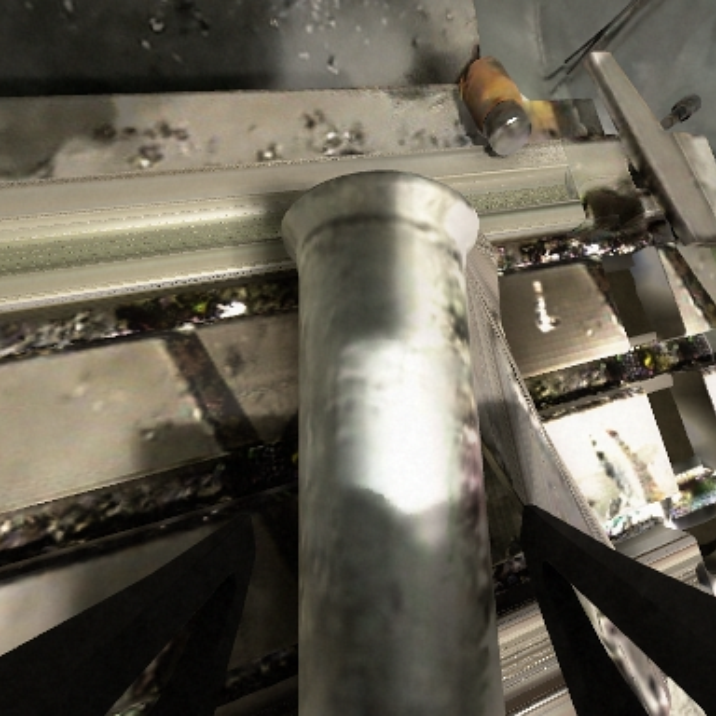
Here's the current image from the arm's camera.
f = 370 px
remaining stroke from fingertips to the grey metal bar at (659, 153):
10.7 centimetres
distance camera to the spot at (198, 137):
14.8 centimetres
the grey metal bar at (659, 153) horizontal offset from tool tip:
right by 13.2 centimetres
claw tip to the spot at (534, 606) distance:
7.1 centimetres
sideways alignment to the spot at (198, 137):
left by 7.3 centimetres
TCP vertical move in camera frame for the grey metal bar at (659, 153):
up
